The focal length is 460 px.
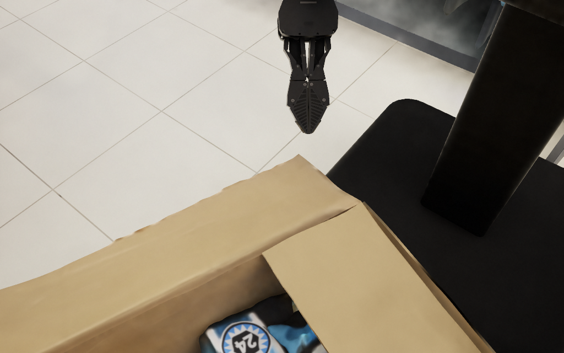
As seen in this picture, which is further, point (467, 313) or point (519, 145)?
point (467, 313)

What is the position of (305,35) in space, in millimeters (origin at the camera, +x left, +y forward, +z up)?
(-32, 618, 190)

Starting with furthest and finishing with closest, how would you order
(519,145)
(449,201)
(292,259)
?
(449,201) > (519,145) > (292,259)

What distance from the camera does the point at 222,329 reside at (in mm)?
648

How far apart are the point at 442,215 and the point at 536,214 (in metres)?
0.212

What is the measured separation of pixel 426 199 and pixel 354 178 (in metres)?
0.167

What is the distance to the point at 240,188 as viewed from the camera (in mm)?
696

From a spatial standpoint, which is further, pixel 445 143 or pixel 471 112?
pixel 445 143

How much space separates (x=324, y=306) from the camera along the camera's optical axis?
51.3cm

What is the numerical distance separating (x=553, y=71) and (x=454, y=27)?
4.436 feet

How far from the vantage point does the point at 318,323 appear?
19.60 inches

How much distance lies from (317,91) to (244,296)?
30.5 centimetres

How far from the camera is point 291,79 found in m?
0.639

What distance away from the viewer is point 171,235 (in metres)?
0.639

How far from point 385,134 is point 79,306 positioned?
83.2cm

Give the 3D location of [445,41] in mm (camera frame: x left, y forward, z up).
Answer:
(-651, 1828, 537)

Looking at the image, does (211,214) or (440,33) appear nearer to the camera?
(211,214)

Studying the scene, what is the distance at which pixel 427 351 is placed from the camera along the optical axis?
47.5cm

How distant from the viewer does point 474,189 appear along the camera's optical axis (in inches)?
35.21

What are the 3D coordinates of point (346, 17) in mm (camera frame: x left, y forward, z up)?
(-286, 2025, 699)

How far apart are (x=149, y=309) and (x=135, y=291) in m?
0.035

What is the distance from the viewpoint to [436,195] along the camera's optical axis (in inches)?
38.26

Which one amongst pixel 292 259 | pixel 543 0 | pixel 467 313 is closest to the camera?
pixel 543 0
